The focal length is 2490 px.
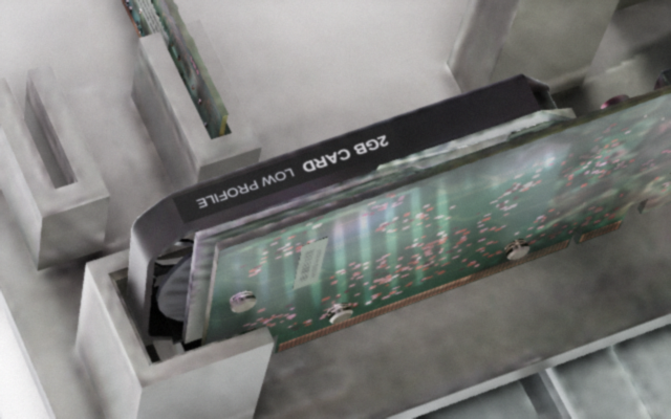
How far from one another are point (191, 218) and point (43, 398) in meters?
0.082

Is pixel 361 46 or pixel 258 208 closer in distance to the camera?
pixel 258 208

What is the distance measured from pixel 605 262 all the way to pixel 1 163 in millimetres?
139

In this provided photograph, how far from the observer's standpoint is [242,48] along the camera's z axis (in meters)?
0.584

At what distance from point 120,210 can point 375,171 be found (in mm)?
94

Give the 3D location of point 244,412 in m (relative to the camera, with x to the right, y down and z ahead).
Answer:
(-0.019, 0.043, 0.532)

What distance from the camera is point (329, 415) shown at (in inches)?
21.37

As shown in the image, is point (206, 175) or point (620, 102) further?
point (206, 175)

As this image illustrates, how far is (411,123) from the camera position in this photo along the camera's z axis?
0.490 m

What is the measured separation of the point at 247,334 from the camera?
505mm

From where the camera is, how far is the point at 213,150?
1.777 ft

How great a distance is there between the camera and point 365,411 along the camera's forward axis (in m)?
0.545

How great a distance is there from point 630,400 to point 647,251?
0.035 metres

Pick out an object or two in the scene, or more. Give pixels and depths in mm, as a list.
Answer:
- gpu (564, 174): 513 mm

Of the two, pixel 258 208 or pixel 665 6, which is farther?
pixel 665 6

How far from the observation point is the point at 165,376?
0.498 m

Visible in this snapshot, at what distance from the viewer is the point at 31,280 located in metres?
0.548

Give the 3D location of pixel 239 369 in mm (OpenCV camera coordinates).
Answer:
(-20, 33, 509)
